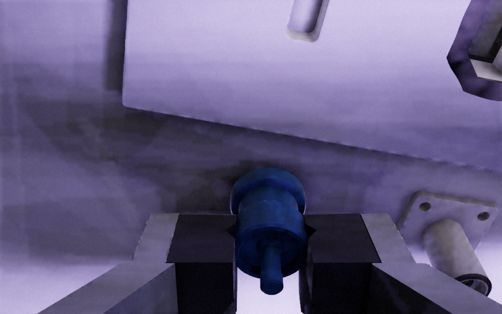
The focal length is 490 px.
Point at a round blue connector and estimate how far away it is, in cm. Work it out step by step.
Location: (262, 191)
Endpoints: (233, 234), (304, 228)
Span in pixels = sqrt((304 - 233)^2 + (234 - 228)^2) = 71 px
Real span: about 1.1 cm
Distance = focal length * real span / span in pixels = 490 * 1.1 / 71 = 7.6 cm
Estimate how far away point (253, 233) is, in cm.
7.6
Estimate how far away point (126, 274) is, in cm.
6.5
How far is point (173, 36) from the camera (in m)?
0.07
